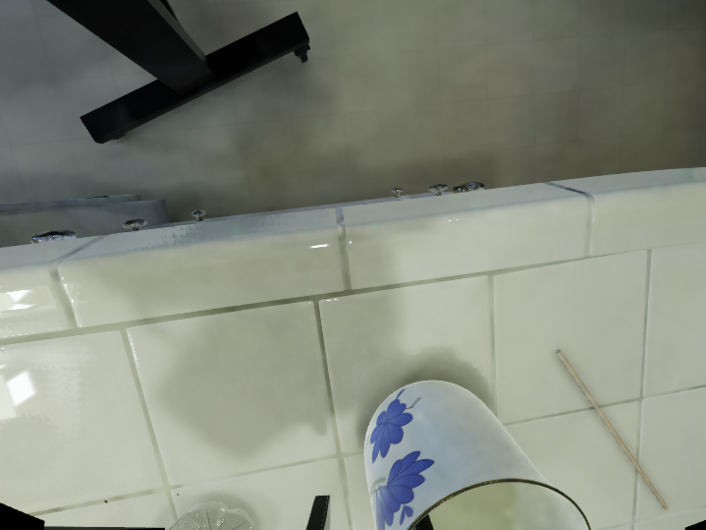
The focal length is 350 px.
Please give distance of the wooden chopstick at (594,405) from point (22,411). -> From the wooden chopstick at (594,405) to point (22,411) it is 366 mm.
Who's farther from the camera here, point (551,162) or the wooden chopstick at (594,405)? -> Of point (551,162) and the wooden chopstick at (594,405), the one farther from the camera is point (551,162).
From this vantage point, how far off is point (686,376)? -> The distance from the camera to point (686,376) is 251 mm.
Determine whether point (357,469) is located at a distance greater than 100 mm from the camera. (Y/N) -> Y
